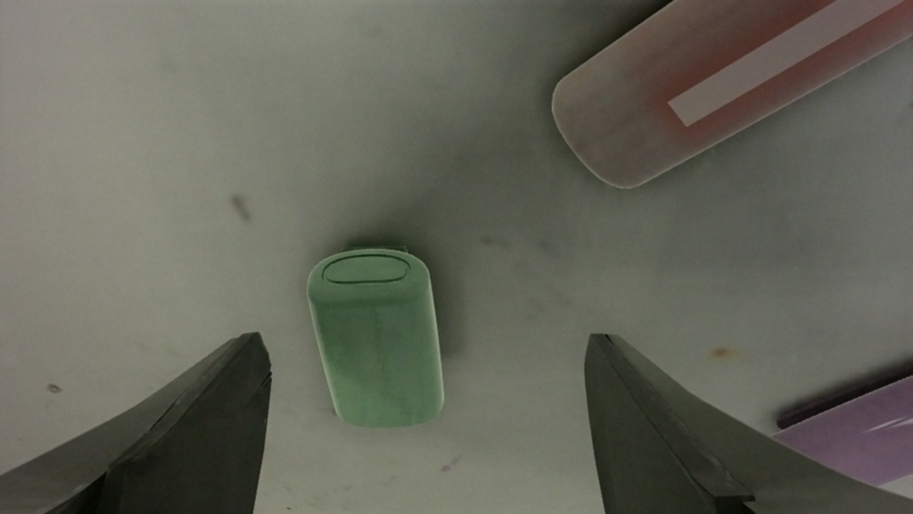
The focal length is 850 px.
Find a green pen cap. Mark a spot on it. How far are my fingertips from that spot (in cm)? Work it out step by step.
Where the fingertips would meet: at (420, 317), depth ~ 14.4 cm
Green pen cap: at (361, 345), depth ~ 16.1 cm
Ahead = object depth - fingertip depth = 16.1 - 14.4 = 1.7 cm
Right of the fingertips ~ -1.2 cm
Down from the fingertips ~ 0.6 cm
Distance = sqrt(ahead**2 + right**2 + down**2) = sqrt(1.7**2 + (-1.2)**2 + 0.6**2) = 2.2 cm
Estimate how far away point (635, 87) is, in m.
0.128
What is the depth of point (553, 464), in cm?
22.2
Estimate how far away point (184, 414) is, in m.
0.110
